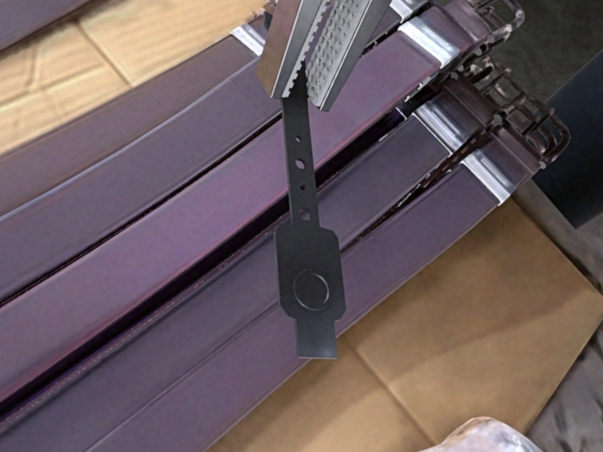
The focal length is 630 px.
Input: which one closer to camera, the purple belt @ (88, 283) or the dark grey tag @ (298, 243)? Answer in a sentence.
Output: When the purple belt @ (88, 283) and the dark grey tag @ (298, 243) are compared by distance to the camera, the closer is the dark grey tag.
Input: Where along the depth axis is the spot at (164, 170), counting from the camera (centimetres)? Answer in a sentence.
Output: Looking through the camera, the spot at (164, 170) is about 32.7 cm away.
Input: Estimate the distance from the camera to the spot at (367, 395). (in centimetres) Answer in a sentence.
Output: The camera sees the spot at (367, 395) at a depth of 37.0 cm.
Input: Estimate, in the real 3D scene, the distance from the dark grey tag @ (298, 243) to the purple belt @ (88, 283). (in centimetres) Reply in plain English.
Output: Straight-line distance, the dark grey tag @ (298, 243) to the purple belt @ (88, 283): 10.8 cm.
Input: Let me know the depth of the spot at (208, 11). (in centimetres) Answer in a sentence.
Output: From the lens, the spot at (208, 11) is about 47.5 cm away.
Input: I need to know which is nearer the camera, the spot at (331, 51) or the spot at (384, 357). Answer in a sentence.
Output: Comparing how far the spot at (331, 51) and the spot at (384, 357) are from the camera, the nearer is the spot at (331, 51).
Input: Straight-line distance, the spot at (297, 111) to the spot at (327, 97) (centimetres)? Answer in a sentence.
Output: From the spot at (297, 111) to the spot at (327, 97) it is 1.4 cm.
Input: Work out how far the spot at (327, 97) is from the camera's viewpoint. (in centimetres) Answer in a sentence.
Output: In this image, the depth of the spot at (327, 97) is roughly 27.3 cm.
